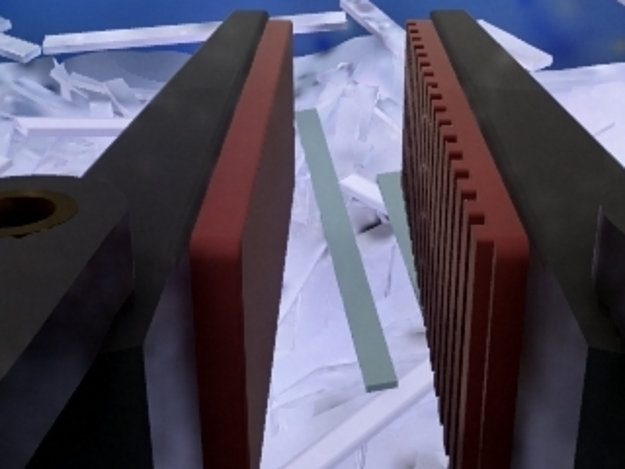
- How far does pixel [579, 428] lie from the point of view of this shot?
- 45 millimetres
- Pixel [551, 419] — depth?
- 50 millimetres
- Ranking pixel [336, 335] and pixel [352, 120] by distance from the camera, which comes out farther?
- Pixel [352, 120]
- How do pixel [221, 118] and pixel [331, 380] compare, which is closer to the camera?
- Pixel [221, 118]
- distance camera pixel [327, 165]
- 168 millimetres
